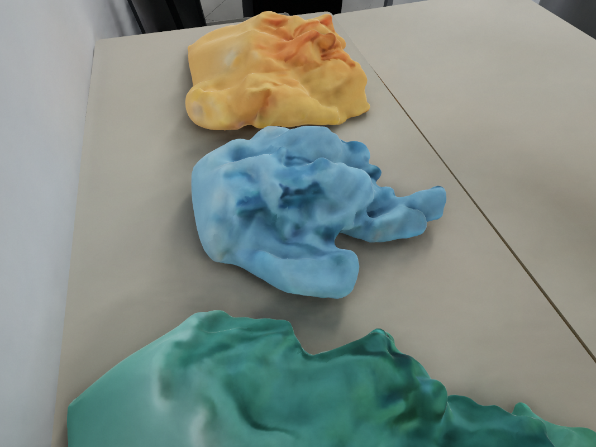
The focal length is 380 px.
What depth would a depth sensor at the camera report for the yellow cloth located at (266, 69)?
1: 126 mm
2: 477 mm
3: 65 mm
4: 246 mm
2
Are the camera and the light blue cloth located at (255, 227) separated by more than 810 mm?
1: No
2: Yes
1
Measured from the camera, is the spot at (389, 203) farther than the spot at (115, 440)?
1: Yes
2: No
1
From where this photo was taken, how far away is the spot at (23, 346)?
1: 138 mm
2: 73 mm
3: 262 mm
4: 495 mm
3
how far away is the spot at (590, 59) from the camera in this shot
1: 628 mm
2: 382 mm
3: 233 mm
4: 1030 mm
1
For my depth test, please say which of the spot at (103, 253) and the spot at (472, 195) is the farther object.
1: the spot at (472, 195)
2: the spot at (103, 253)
1
